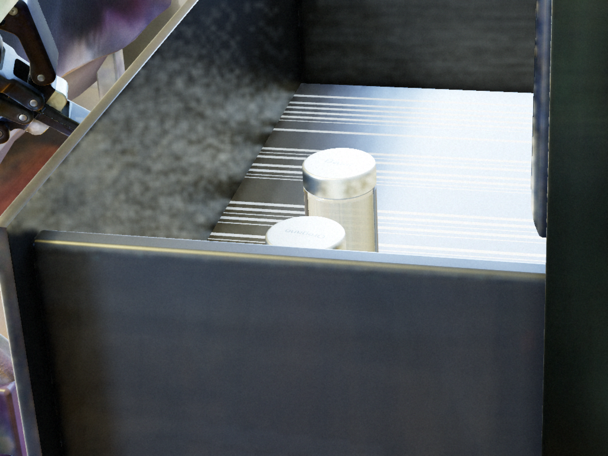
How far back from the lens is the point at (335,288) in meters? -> 0.733 meters
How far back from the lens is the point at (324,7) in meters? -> 1.253 meters
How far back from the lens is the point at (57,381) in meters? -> 0.797 meters
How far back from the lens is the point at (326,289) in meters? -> 0.734 meters
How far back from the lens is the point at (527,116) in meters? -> 1.207 meters
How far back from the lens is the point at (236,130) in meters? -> 1.107 meters
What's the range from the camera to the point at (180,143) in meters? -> 0.985 meters
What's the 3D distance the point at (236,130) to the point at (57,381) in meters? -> 0.352 meters
